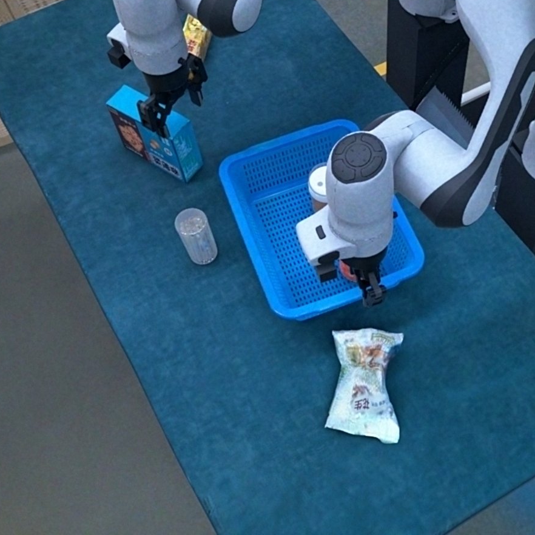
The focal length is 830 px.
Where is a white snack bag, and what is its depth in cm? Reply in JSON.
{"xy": [367, 384], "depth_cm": 130.5}
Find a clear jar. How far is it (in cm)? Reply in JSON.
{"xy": [201, 244], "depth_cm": 144.6}
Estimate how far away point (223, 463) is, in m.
1.319
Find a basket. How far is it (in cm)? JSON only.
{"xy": [273, 276], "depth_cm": 142.8}
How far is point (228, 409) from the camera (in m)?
1.365
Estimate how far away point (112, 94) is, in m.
1.729
